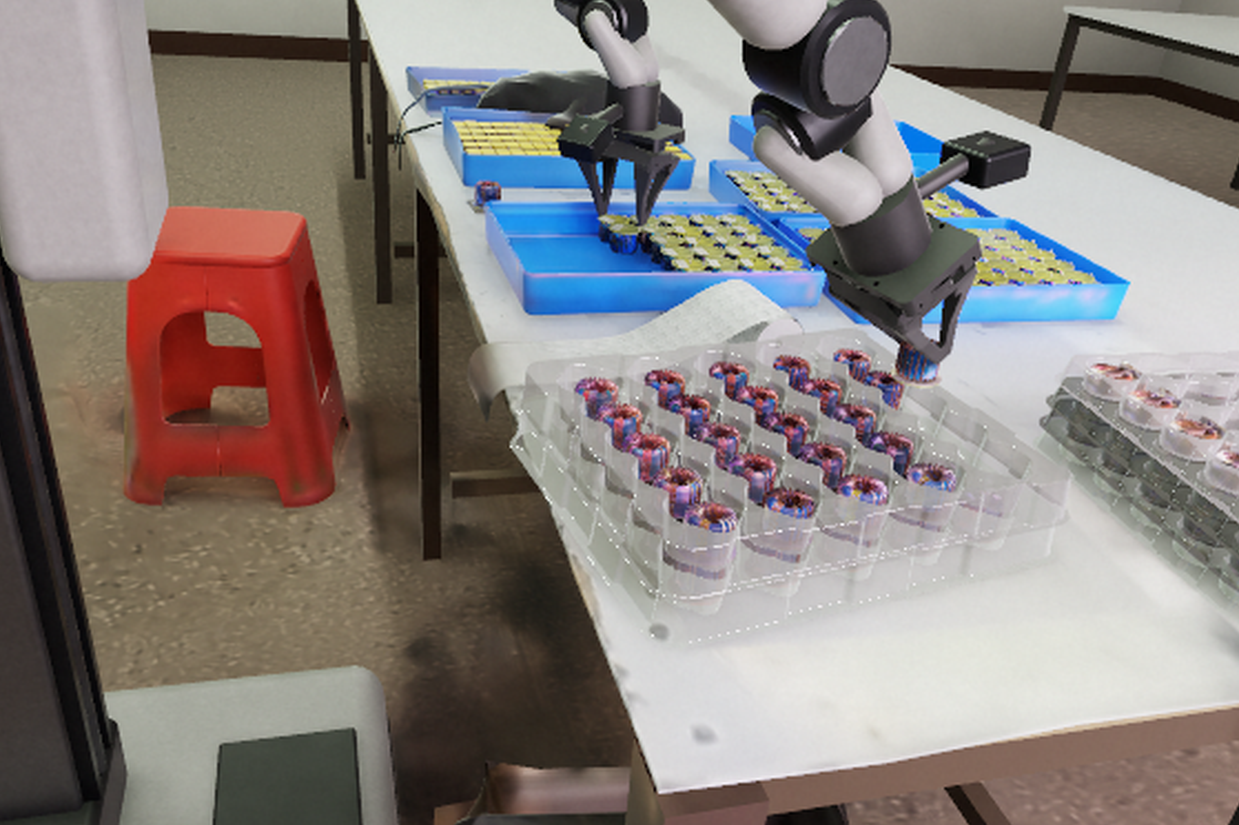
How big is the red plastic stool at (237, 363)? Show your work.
Actual span: about 49.9 cm
Edges: (235, 476), (241, 208)
Span in pixels = sqrt((241 - 235)^2 + (476 - 208)^2) = 268 px
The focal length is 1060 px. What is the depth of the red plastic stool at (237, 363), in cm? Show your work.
Depth = focal length * actual span / span in pixels = 1060 * 49.9 / 268 = 197.4 cm
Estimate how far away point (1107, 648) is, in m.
0.633
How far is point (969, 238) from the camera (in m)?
0.655
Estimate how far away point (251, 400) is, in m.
2.335
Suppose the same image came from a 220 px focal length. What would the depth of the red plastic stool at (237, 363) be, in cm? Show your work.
Depth = focal length * actual span / span in pixels = 220 * 49.9 / 268 = 41.0 cm
